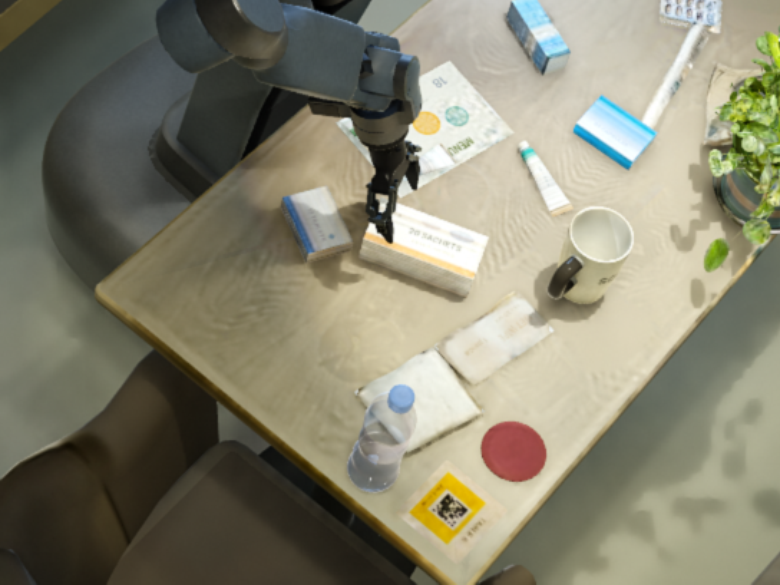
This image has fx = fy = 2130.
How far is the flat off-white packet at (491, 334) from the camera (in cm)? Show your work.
Physical size: about 7.6 cm
Opposite edges: (479, 316), (509, 361)
Size in the image = sqrt((509 - 479)^2 + (361 - 316)^2) = 54 px
Distance from the camera = focal length * physical size / size in the image = 2130 * 7.6 / 54 = 299.8 cm
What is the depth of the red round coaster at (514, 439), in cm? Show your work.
Physical size: about 9.0 cm
Opposite edges: (480, 451), (546, 451)
Size in the image = 546 - 480 = 66 px
Distance from the camera = focal length * physical size / size in the image = 2130 * 9.0 / 66 = 290.5 cm
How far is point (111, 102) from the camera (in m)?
3.564
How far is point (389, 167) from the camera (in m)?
2.809
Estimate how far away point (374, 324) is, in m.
2.913
